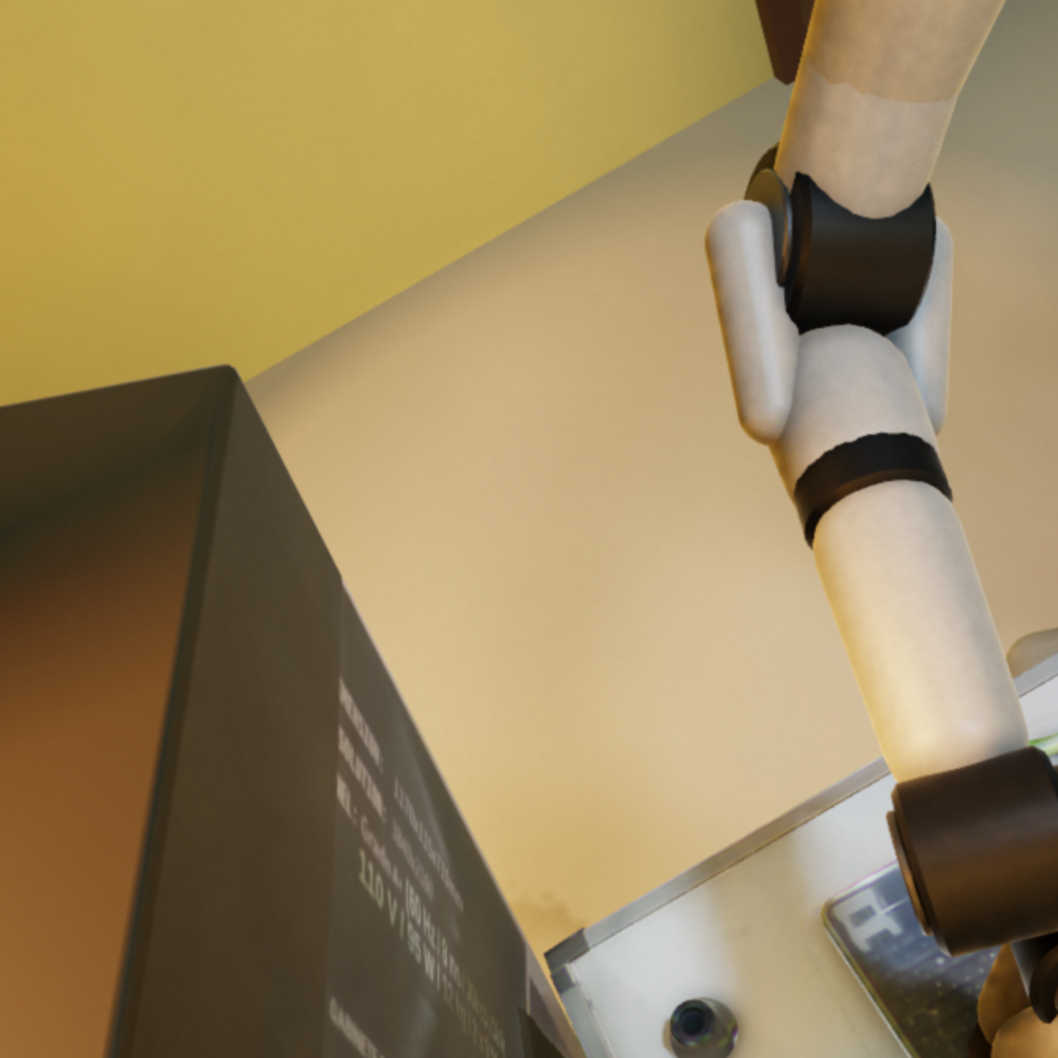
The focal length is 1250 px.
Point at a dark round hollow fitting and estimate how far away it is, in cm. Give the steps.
Position in the image: (702, 1043)
Endpoints: (668, 1032), (737, 1032)
Span in the image = 737 - 668 = 69 px
Physical span: about 3.9 cm
Distance from the camera = focal length * physical span / span in the image = 1250 * 3.9 / 69 = 70.7 cm
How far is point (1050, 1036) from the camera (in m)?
0.45
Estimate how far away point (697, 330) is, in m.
2.23
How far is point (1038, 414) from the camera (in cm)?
185.7
